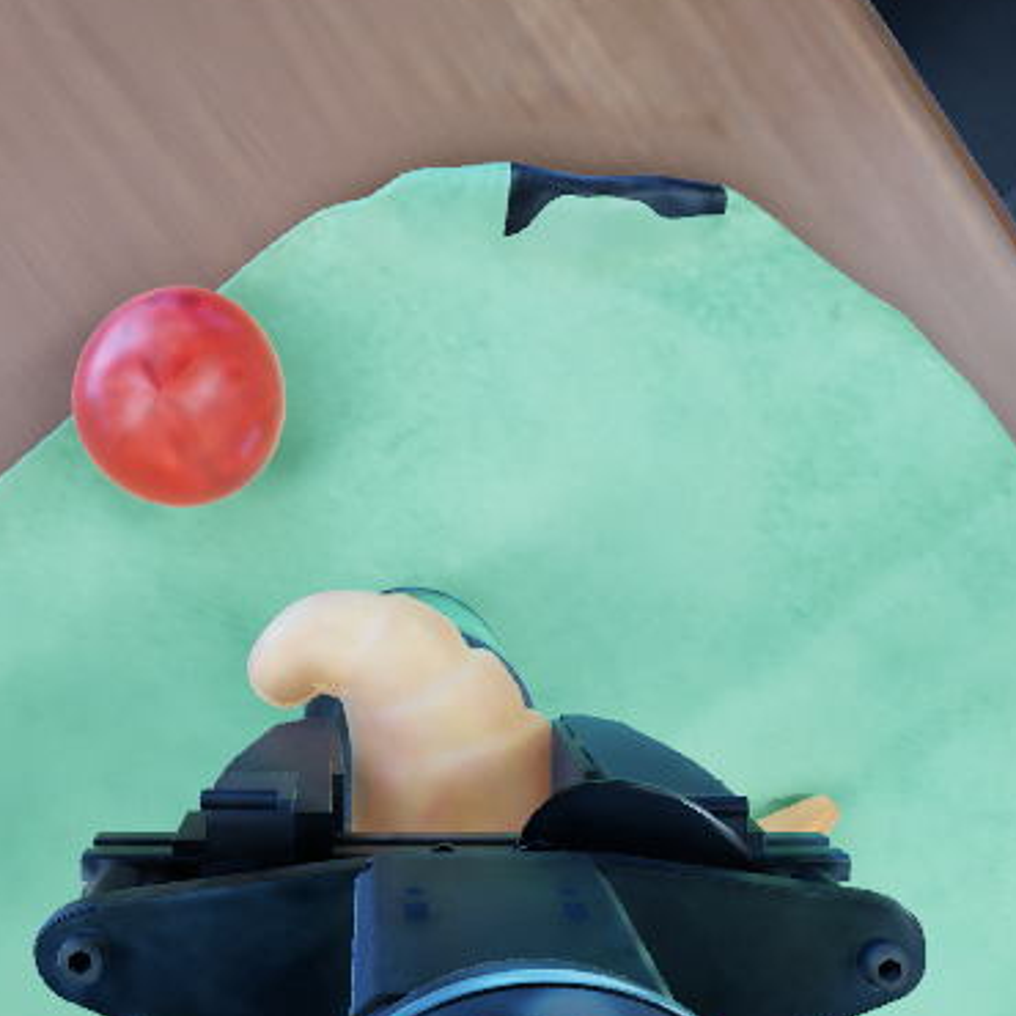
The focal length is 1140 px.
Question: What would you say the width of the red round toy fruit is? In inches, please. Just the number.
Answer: 1.7

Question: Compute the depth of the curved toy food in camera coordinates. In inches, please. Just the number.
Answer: 7.0

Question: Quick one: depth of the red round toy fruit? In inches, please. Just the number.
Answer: 8.8

